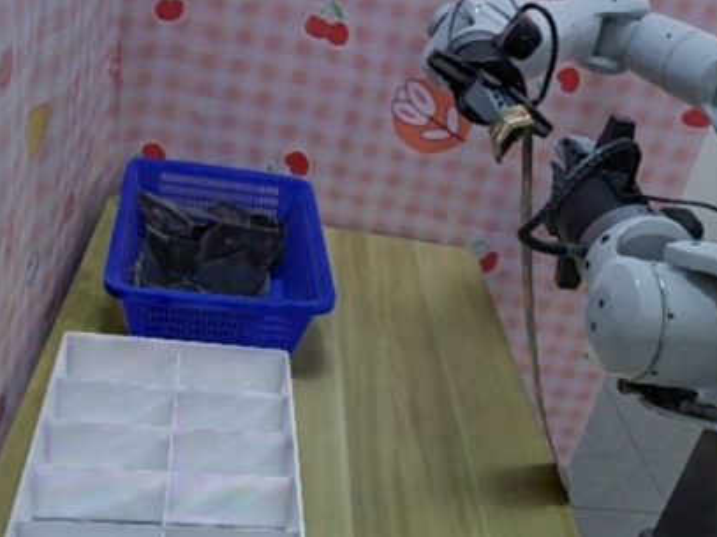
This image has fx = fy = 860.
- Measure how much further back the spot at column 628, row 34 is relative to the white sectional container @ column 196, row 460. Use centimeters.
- roughly 25.7 centimeters
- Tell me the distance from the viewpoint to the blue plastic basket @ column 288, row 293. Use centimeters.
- roughly 119.8 centimeters
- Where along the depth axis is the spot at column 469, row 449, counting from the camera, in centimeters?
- roughly 102.7 centimeters
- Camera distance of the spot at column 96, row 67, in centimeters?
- roughly 111.2 centimeters
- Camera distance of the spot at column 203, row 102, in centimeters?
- roughly 130.6 centimeters
